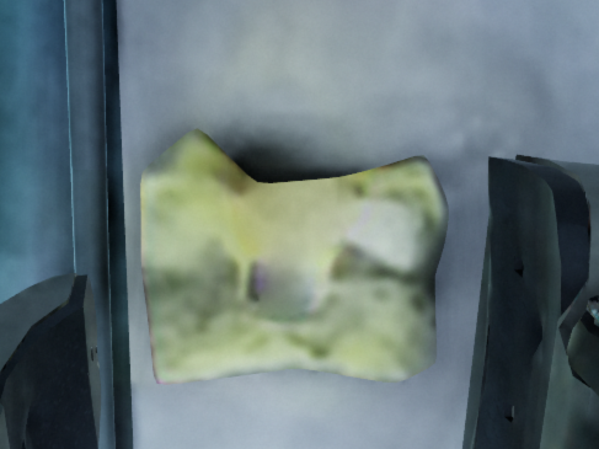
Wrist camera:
The estimated depth of the yellow sponge at pixel column 240, row 282 from the camera is 99 mm.
The estimated depth of point column 301, row 298 from the camera is 101 mm.
The estimated depth of point column 528, row 20 from the camera is 106 mm.
The estimated depth of point column 545, row 273 from the camera is 69 mm.
